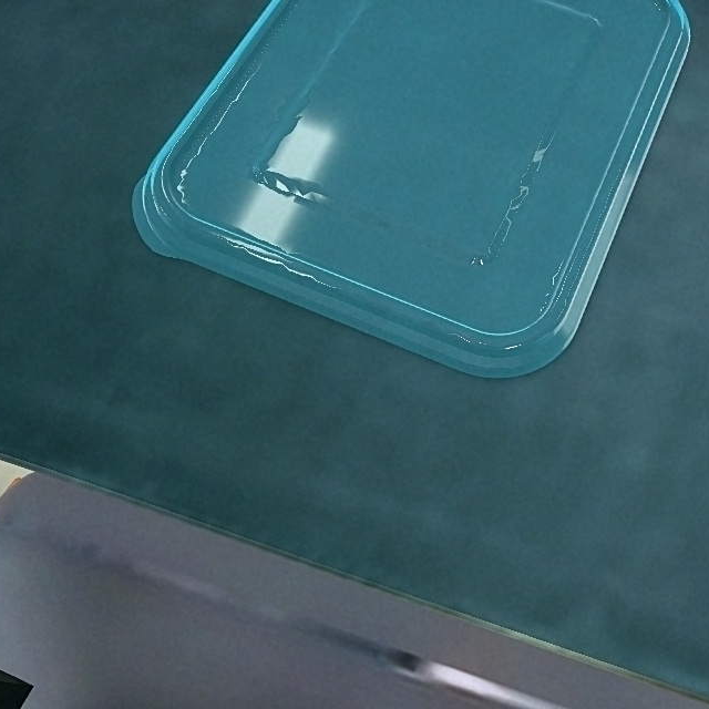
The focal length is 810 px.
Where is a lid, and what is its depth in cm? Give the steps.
Position in the image: (484, 228)
Opposite edges: (231, 54), (625, 207)
Apparent size = sqrt((625 - 231)^2 + (207 - 54)^2) = 423 px
Real size ≈ 11.5 cm
Depth = focal length * real size / apparent size = 810 * 11.5 / 423 = 22.0 cm
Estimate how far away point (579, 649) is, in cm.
17.3
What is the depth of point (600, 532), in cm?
18.3
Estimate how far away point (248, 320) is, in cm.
20.0
